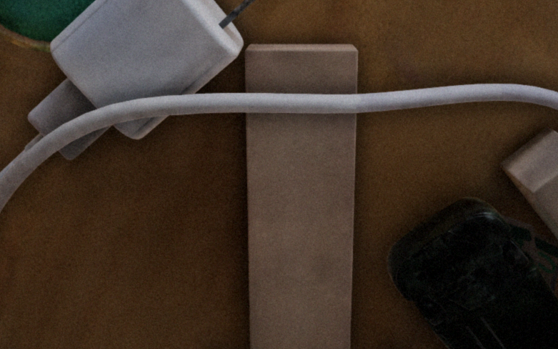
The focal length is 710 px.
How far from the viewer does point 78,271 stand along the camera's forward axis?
18.1 cm

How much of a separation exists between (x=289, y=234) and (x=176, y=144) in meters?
0.036

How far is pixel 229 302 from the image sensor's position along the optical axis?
0.599 ft

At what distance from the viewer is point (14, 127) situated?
172mm

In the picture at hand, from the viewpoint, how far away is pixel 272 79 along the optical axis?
0.501 feet

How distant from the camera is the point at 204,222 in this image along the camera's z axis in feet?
0.581

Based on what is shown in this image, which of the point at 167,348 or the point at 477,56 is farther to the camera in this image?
the point at 167,348

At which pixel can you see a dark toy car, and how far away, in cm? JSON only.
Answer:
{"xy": [530, 342], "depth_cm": 16.5}

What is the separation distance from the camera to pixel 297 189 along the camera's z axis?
0.159 metres

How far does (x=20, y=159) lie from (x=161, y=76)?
0.034 m

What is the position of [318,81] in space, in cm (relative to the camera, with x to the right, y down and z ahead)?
(0.8, -2.0, 15.3)

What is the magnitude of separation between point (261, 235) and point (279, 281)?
1.2 centimetres

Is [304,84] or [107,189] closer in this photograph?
[304,84]

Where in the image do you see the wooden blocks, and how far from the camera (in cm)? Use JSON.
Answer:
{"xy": [294, 261], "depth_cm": 16.3}

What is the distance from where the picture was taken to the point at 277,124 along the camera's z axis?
0.510 feet

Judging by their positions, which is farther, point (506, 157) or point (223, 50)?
point (506, 157)

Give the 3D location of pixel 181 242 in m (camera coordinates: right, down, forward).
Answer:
(-0.025, 0.017, 0.179)

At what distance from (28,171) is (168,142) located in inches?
1.44

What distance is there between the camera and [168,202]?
17.6cm
